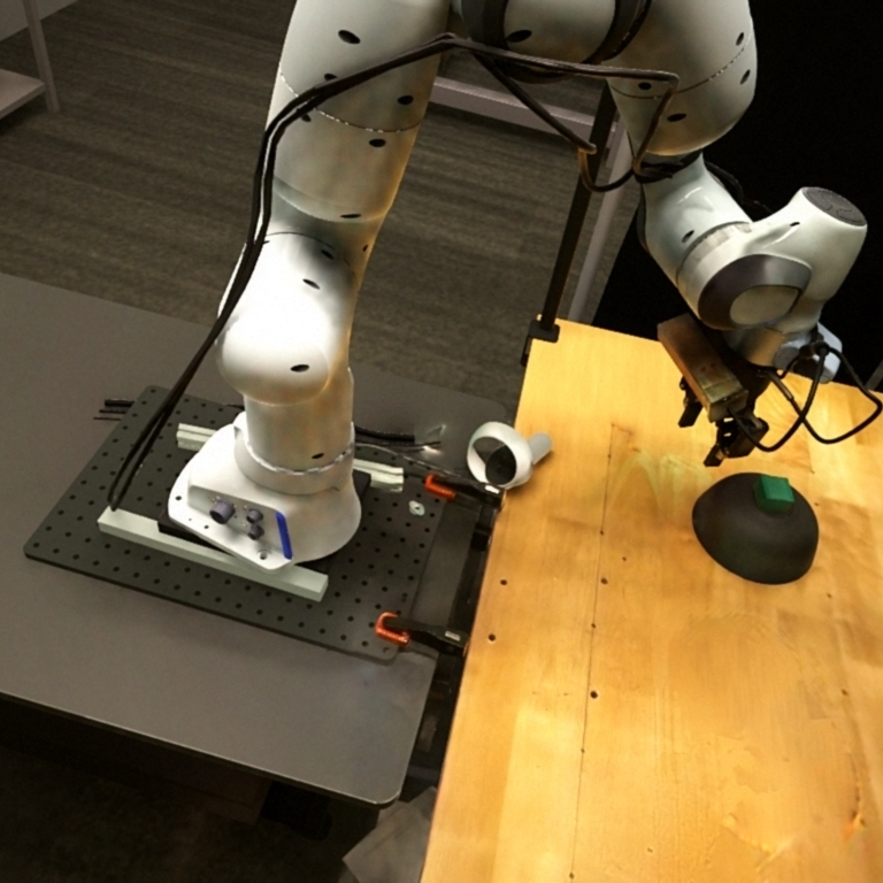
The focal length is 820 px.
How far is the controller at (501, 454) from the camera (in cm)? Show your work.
True size ≈ 9.7 cm
Endpoints: (468, 448), (535, 462)
Apparent size = sqrt((535 - 468)^2 + (462 - 448)^2) = 68 px
Depth = focal length * true size / apparent size = 820 * 9.7 / 68 = 117.0 cm
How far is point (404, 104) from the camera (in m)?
0.570
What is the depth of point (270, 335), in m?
0.632
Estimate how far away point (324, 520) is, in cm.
91.2
